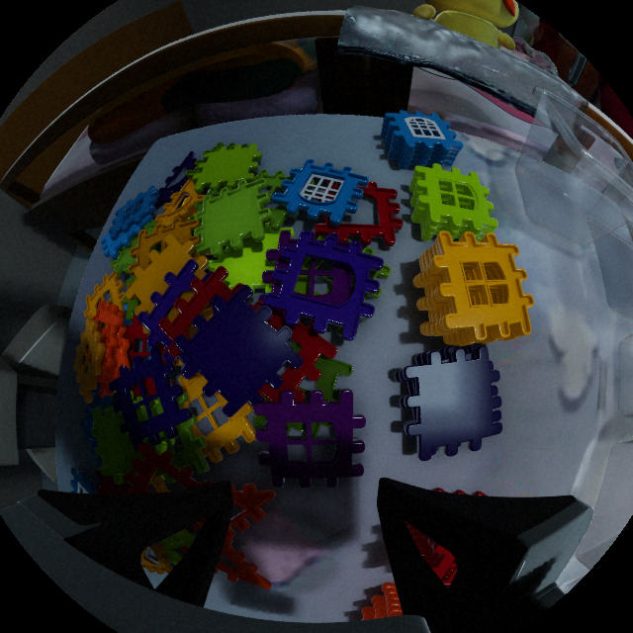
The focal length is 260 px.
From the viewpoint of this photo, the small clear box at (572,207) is 10.5 cm away.
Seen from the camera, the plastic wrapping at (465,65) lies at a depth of 12.6 cm.
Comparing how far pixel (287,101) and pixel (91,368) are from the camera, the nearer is pixel (91,368).
